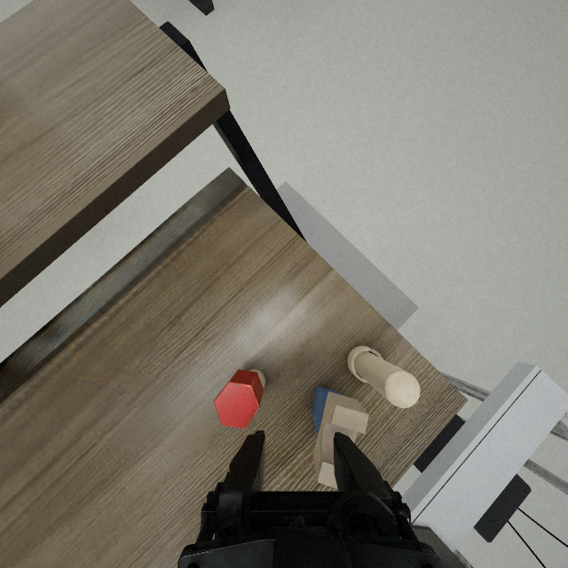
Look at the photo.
Operator: need distance the tall wooden cylinder at (406, 389) to the red faceted block at (230, 405)
(in centimeters) Number only.
Robot: 15.5
Operator: need distance the wooden ring at (351, 358) to the spot at (181, 445)
(in centimeters) Number only.
Robot: 23.6
Operator: need distance the spot at (382, 369) to the spot at (148, 405)
(in centimeters) Number only.
Robot: 28.1
Operator: need distance the spot at (64, 107) to the spot at (245, 274)
(in centimeters) Number only.
Robot: 20.6
